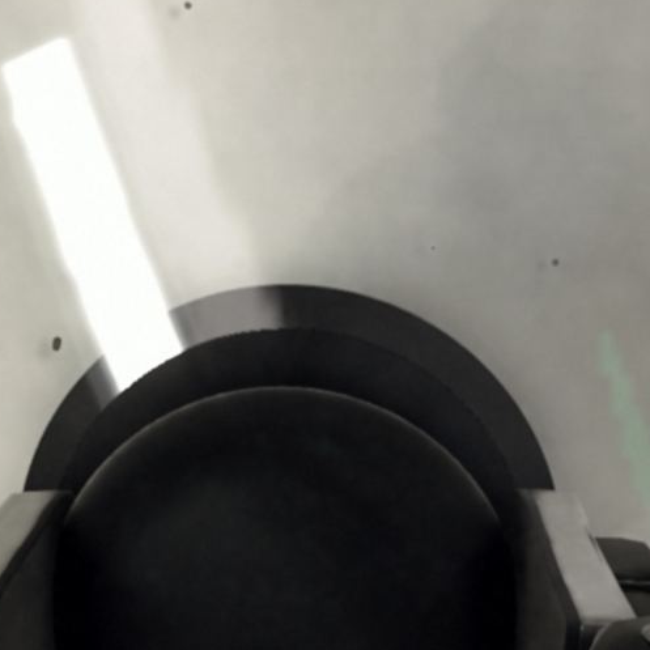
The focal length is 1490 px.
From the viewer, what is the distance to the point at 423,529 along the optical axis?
5.38 inches

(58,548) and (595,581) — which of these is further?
(58,548)

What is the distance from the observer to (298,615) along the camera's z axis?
13.5cm

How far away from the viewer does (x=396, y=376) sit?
157mm

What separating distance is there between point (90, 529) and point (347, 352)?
3.4 cm

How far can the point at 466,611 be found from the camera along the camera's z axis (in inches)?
5.43

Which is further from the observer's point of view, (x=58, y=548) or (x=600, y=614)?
(x=58, y=548)

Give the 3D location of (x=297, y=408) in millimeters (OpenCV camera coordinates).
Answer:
(-3, 8, 139)

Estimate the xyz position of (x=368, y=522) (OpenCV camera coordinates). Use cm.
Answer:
(0.4, 1.8, 13.5)

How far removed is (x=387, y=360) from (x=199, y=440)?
2.7 cm

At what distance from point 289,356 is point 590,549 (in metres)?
0.041

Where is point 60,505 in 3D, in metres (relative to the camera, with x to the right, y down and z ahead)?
(-0.026, 0.017, 0.146)

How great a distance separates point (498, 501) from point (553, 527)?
2.4cm

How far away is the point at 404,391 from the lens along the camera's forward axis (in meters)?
0.157

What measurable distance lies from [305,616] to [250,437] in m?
0.017

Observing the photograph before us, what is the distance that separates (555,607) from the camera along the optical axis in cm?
12.1

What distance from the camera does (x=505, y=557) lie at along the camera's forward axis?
0.466ft

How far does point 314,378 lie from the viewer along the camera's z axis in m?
0.156

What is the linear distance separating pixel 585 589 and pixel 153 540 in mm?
40

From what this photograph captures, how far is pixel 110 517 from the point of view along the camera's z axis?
5.46 inches
